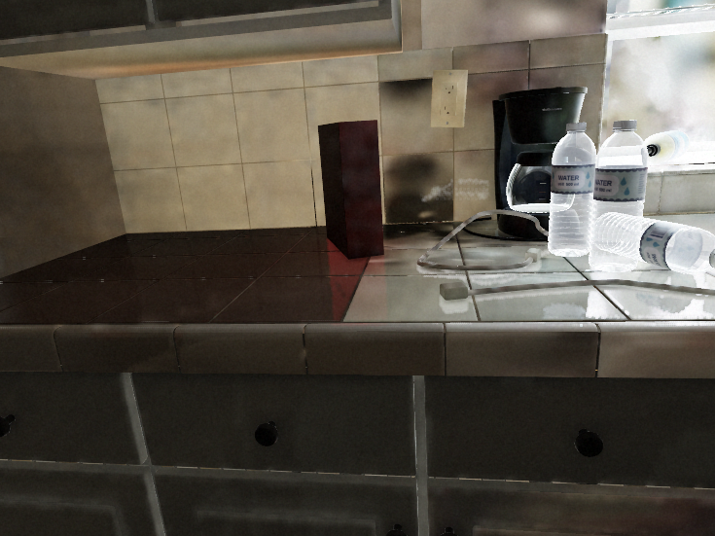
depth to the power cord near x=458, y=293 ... 58cm
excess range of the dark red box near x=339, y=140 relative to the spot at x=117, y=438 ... 13cm
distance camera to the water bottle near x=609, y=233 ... 63cm
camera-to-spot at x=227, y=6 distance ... 68cm
